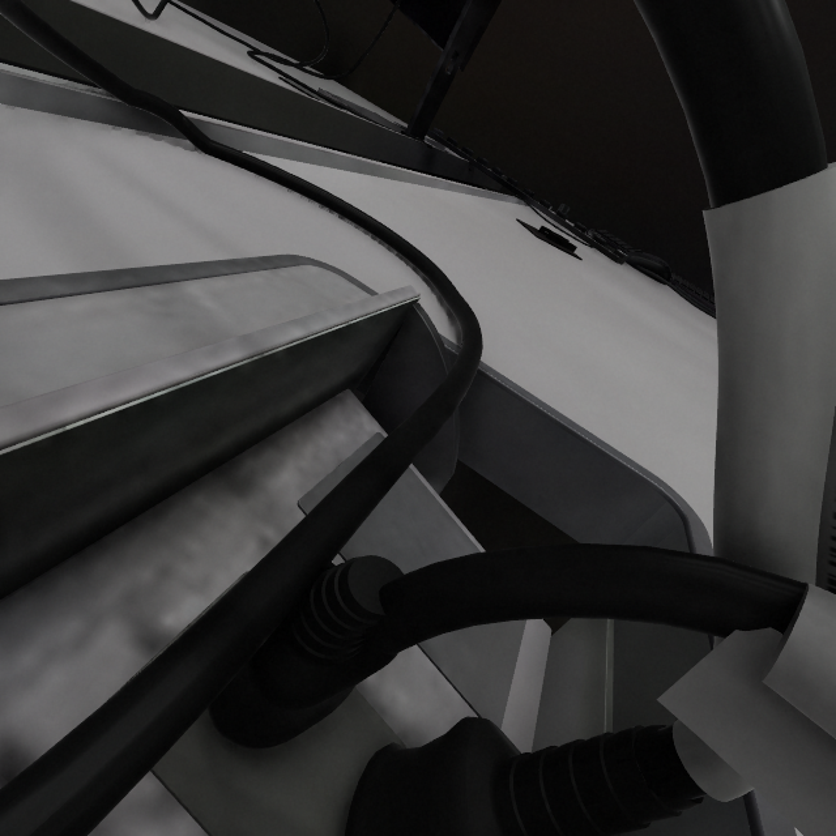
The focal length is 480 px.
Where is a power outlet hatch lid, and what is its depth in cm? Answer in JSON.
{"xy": [127, 395], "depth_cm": 6.3}
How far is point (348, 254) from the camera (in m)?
0.195
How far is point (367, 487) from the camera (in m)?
0.076
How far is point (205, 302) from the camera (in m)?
0.111
